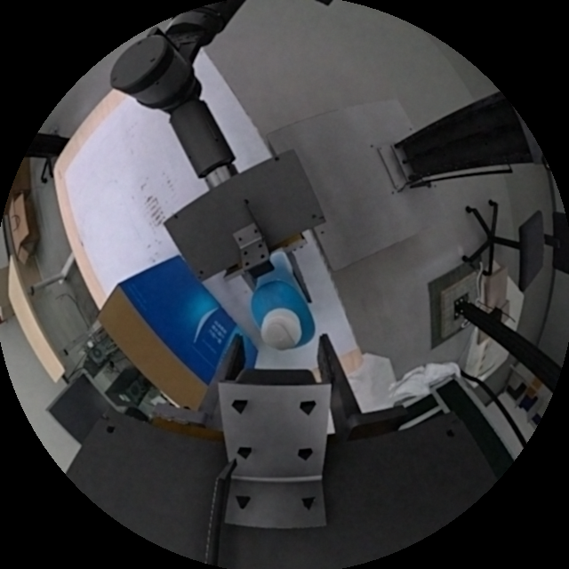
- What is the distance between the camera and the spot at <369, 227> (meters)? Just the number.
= 0.638
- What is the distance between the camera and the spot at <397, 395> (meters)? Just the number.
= 1.289
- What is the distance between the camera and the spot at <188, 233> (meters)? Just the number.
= 0.190
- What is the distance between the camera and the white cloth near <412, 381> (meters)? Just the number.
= 1.259
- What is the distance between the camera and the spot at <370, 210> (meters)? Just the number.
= 0.619
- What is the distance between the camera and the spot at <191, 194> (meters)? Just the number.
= 0.300
